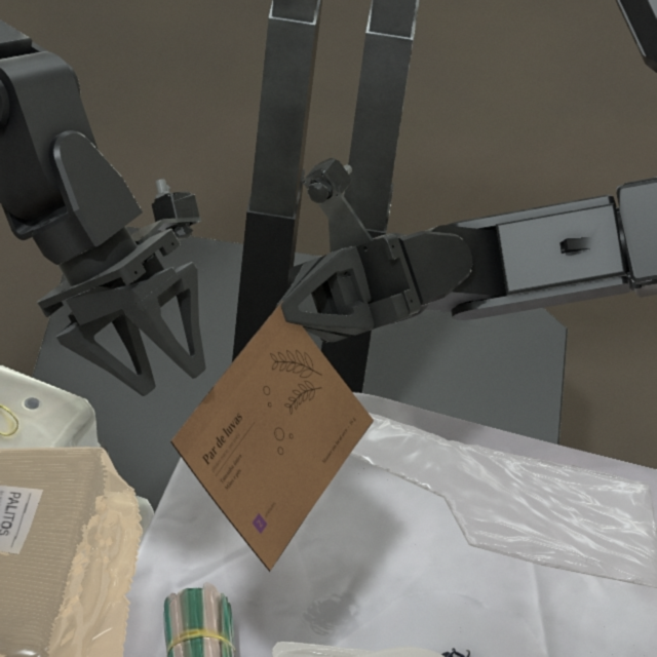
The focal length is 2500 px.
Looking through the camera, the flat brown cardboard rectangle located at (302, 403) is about 1.92 meters away.
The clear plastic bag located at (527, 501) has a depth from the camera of 2.17 meters.
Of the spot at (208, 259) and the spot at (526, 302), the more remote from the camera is the spot at (208, 259).
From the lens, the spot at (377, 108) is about 2.44 meters away.
